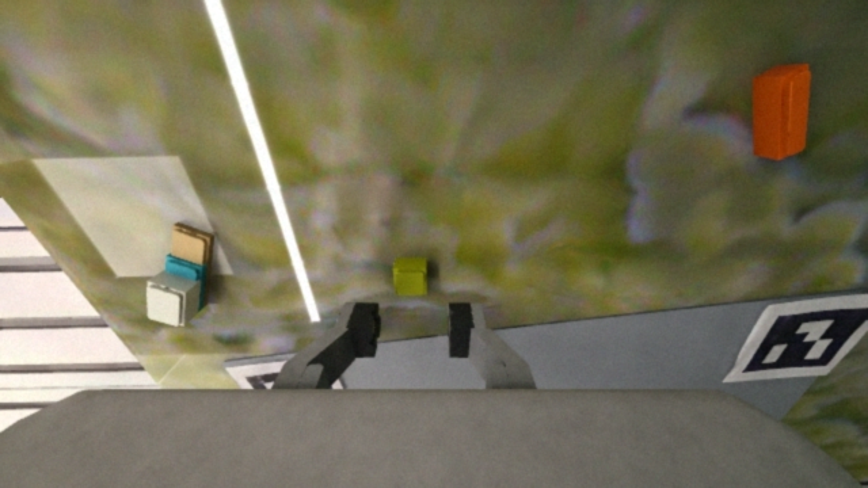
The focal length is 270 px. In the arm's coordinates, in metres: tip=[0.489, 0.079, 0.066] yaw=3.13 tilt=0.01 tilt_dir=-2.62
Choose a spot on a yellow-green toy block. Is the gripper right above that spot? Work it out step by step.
Yellow-green toy block: pixel (411, 267)
Where the gripper would land: (416, 285)
Error right in the picture ≈ -0.001 m
Error up in the picture ≈ 0.018 m
Picture right, in the arm's axes = (cos(yaw), sin(yaw)) = (cos(3.13), sin(3.13)) = (-1.000, 0.012)
Picture up, in the arm's axes = (-sin(yaw), cos(yaw)) = (-0.012, -1.000)
Move = error right × picture right + error up × picture up = -0.001 × (-1.000, 0.012) + 0.018 × (-0.012, -1.000) = (0.001, -0.018) m
Target = tip + move = (0.489, 0.079) + (0.001, -0.018) = (0.490, 0.061) m
Length of the move = √(0.001² + (-0.018)²) = 0.018 m
Lined up (within 0.02 m)? 0.018 < 0.02, so yes
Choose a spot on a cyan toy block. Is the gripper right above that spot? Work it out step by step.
Cyan toy block: pixel (179, 265)
Where the gripper would land: (416, 285)
Error right in the picture ≈ -0.109 m
Error up in the picture ≈ 0.019 m
Picture right, in the arm's axes = (cos(yaw), sin(yaw)) = (cos(3.13), sin(3.13)) = (-1.000, 0.012)
Picture up, in the arm's axes = (-sin(yaw), cos(yaw)) = (-0.012, -1.000)
Move = error right × picture right + error up × picture up = -0.109 × (-1.000, 0.012) + 0.019 × (-0.012, -1.000) = (0.109, -0.020) m
Target = tip + move = (0.489, 0.079) + (0.109, -0.020) = (0.598, 0.059) m
Length of the move = √(0.109² + (-0.020)²) = 0.111 m
Lined up (within 0.02 m)? 0.111 ≥ 0.02, so no
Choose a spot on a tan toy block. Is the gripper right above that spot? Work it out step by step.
Tan toy block: pixel (186, 246)
Where the gripper would land: (416, 285)
Error right in the picture ≈ -0.104 m
Error up in the picture ≈ 0.028 m
Picture right, in the arm's axes = (cos(yaw), sin(yaw)) = (cos(3.13), sin(3.13)) = (-1.000, 0.012)
Picture up, in the arm's axes = (-sin(yaw), cos(yaw)) = (-0.012, -1.000)
Move = error right × picture right + error up × picture up = -0.104 × (-1.000, 0.012) + 0.028 × (-0.012, -1.000) = (0.104, -0.029) m
Target = tip + move = (0.489, 0.079) + (0.104, -0.029) = (0.593, 0.050) m
Length of the move = √(0.104² + (-0.029)²) = 0.108 m
Lined up (within 0.02 m)? 0.108 ≥ 0.02, so no
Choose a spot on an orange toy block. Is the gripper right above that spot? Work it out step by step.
Orange toy block: pixel (785, 110)
Where the gripper would land: (416, 285)
Error right in the picture ≈ 0.133 m
Error up in the picture ≈ 0.085 m
Picture right, in the arm's axes = (cos(yaw), sin(yaw)) = (cos(3.13), sin(3.13)) = (-1.000, 0.012)
Picture up, in the arm's axes = (-sin(yaw), cos(yaw)) = (-0.012, -1.000)
Move = error right × picture right + error up × picture up = 0.133 × (-1.000, 0.012) + 0.085 × (-0.012, -1.000) = (-0.134, -0.083) m
Target = tip + move = (0.489, 0.079) + (-0.134, -0.083) = (0.355, -0.004) m
Length of the move = √((-0.134)² + (-0.083)²) = 0.158 m
Lined up (within 0.02 m)? 0.158 ≥ 0.02, so no
